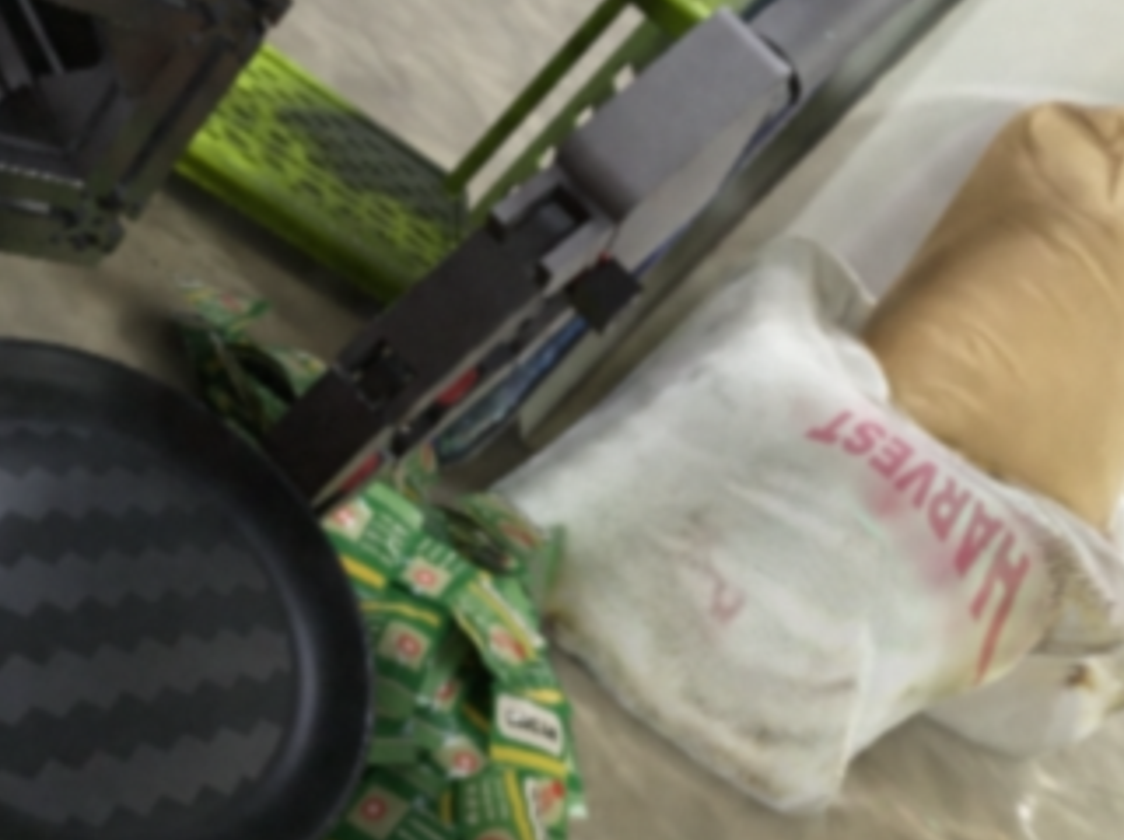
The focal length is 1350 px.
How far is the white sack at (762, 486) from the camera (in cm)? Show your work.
True size ≈ 37.6 cm
Edges: (647, 359), (952, 696)
Apparent size = √((952 − 647)² + (696 − 359)²) = 455 px
Distance = focal length × true size / apparent size = 1350 × 37.6 / 455 = 111.6 cm
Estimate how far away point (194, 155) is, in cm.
120.4
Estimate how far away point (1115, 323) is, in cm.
102.9
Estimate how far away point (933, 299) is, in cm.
106.0
